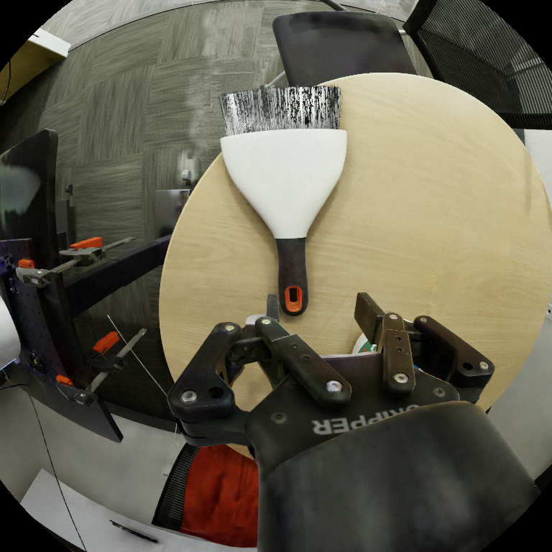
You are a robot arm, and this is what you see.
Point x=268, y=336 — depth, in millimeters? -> approximately 107 mm
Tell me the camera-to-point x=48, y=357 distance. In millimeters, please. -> approximately 261 mm
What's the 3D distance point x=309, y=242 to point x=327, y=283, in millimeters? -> approximately 60 mm
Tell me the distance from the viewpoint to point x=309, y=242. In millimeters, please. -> approximately 290 mm
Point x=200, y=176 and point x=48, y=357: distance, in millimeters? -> approximately 890 mm
